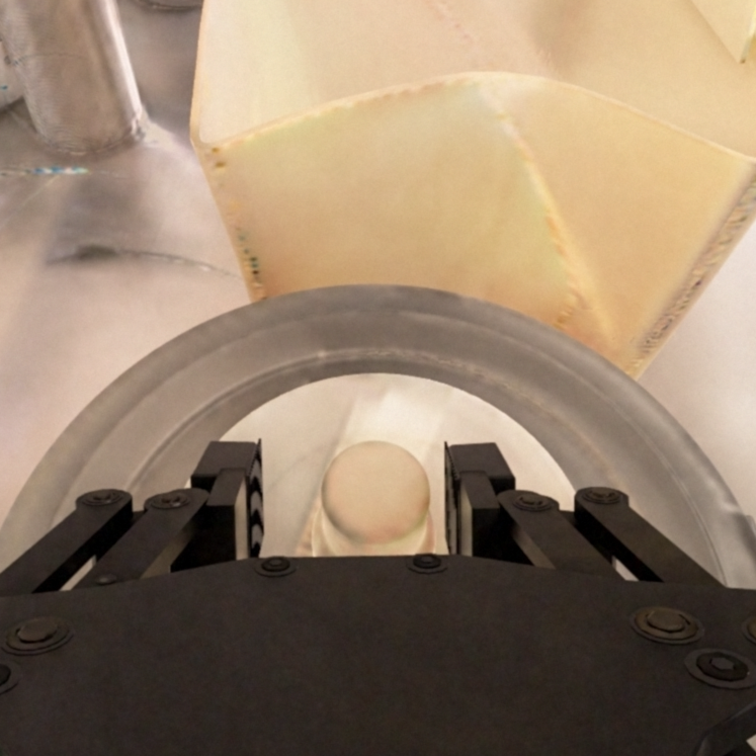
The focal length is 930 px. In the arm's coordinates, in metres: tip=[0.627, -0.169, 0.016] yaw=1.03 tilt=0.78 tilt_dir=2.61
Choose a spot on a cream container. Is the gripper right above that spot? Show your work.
Cream container: at (362, 112)
Spot straight below the gripper: (354, 523)
Error right in the picture ~ 0.002 m
Error up in the picture ~ 0.119 m
Picture right, in the arm's axes = (cos(yaw), sin(yaw)) = (cos(1.03), sin(1.03)) = (0.515, 0.857)
Picture up, in the arm's axes = (-sin(yaw), cos(yaw)) = (-0.857, 0.515)
Move = error right * picture right + error up * picture up = 0.002 * (0.515, 0.857) + 0.119 * (-0.857, 0.515) = (-0.101, 0.063) m
New position = tip + move = (0.627, -0.169) + (-0.101, 0.063) = (0.526, -0.106) m
Length of the move = sqrt((-0.101)**2 + 0.063**2) = 0.119 m
Lined up (within 0.02 m)? 0.119 >= 0.02, so no
